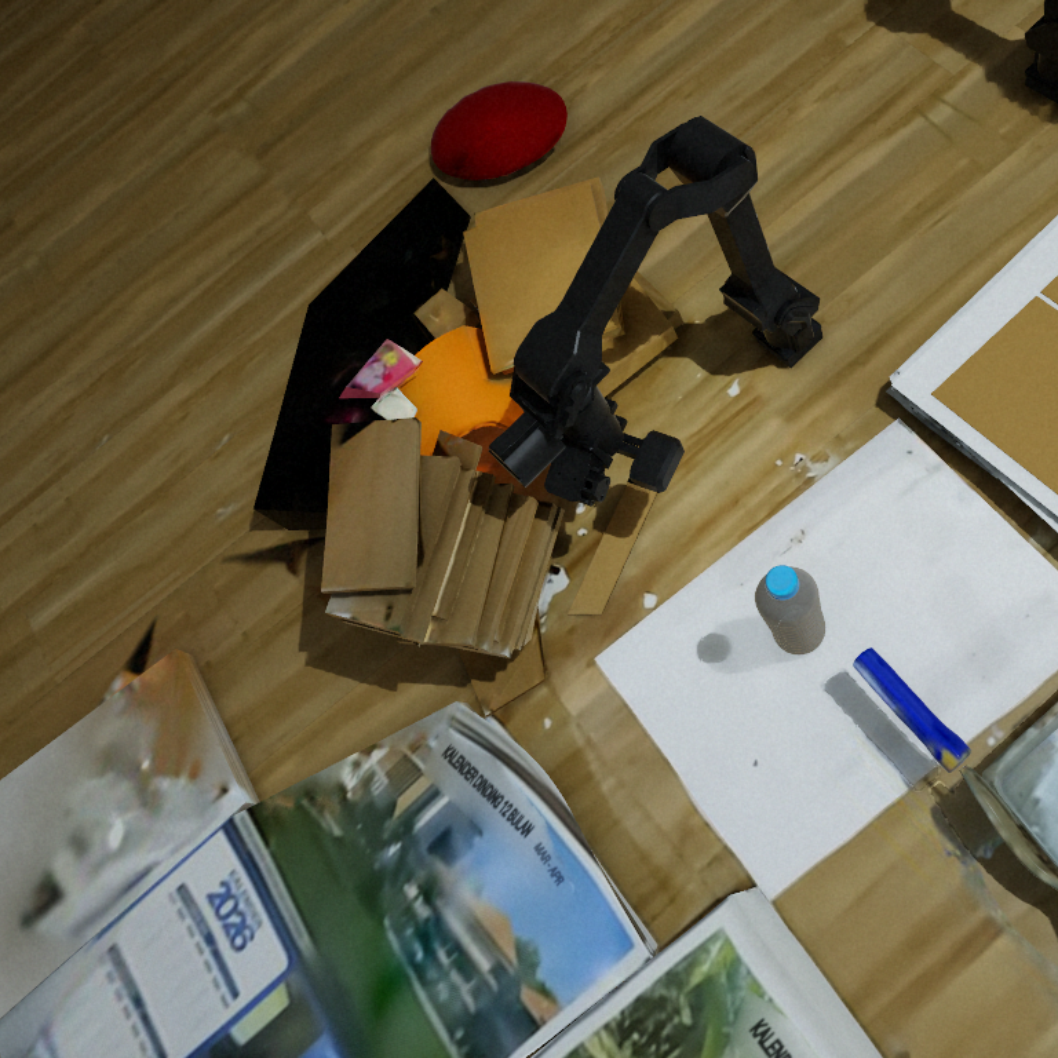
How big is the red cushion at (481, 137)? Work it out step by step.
Actual span ≈ 21.6 cm
Edge pixels: (434, 161), (562, 97)
Span in the image = √((562 - 434)² + (161 - 97)²) = 143 px
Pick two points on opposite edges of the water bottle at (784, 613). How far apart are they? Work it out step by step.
Actual span ≈ 5.9 cm
Edge pixels: (764, 621), (820, 602)
Span in the image = √((820 - 764)² + (621 - 602)²) = 59 px
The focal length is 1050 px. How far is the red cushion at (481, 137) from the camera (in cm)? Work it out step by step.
Distance = focal length × actual span / span in the image = 1050 × 21.6 / 143 = 158.6 cm
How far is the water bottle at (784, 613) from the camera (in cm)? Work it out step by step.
Distance = focal length × actual span / span in the image = 1050 × 5.9 / 59 = 105.0 cm
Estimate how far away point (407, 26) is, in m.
1.765
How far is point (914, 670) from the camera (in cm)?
117.1
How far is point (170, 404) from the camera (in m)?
1.610
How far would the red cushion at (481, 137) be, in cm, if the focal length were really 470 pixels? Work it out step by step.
Distance = focal length × actual span / span in the image = 470 × 21.6 / 143 = 71.0 cm
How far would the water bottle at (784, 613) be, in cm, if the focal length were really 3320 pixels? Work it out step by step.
Distance = focal length × actual span / span in the image = 3320 × 5.9 / 59 = 332.0 cm
